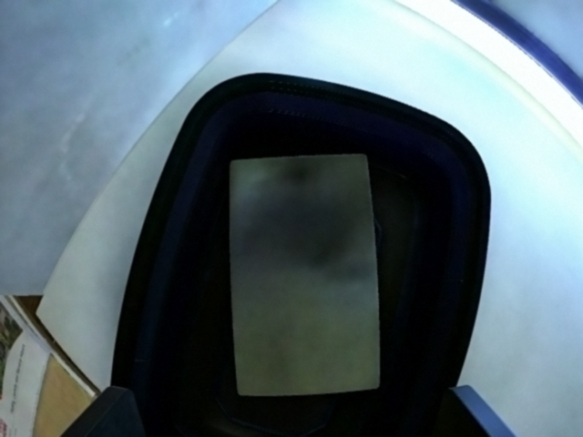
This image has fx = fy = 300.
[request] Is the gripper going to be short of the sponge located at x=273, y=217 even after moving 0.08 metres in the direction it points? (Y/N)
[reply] N.
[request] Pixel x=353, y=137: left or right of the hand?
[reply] Right.
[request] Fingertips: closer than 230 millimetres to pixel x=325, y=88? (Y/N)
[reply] Y.
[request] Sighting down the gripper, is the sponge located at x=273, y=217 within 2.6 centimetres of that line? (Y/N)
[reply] N.
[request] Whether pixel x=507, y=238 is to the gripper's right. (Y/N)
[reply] Y.
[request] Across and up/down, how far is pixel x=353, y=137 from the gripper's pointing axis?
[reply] Right 3.2 centimetres, up 9.1 centimetres.
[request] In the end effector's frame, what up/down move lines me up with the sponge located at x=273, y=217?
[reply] Up 5.1 centimetres.
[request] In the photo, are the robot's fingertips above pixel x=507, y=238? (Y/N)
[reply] N.
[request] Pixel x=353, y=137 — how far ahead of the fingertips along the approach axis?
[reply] 7.7 centimetres.
